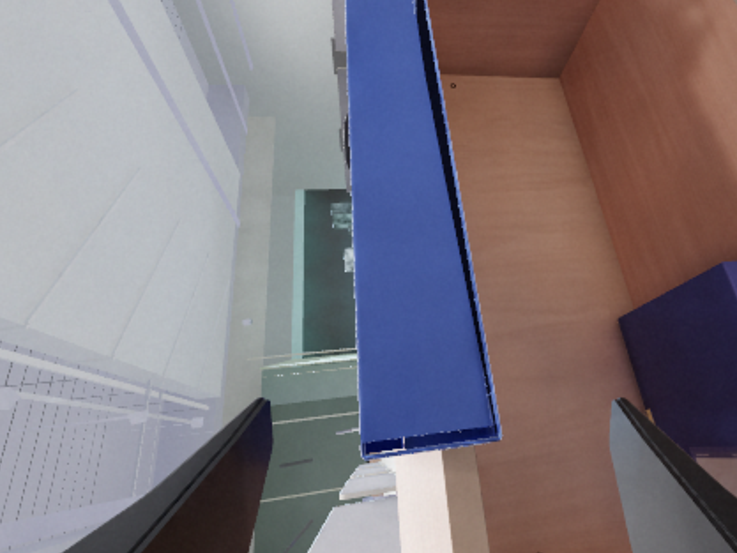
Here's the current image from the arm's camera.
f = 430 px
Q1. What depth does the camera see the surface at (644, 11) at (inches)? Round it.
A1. 22 inches

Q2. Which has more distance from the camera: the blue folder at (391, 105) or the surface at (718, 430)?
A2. The surface at (718, 430)

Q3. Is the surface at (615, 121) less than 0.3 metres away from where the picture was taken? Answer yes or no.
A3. No

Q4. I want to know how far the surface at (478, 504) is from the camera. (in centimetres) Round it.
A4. 21 centimetres

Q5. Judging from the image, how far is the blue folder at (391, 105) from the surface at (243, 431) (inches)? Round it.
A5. 5 inches

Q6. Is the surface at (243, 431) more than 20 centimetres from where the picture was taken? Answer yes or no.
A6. No

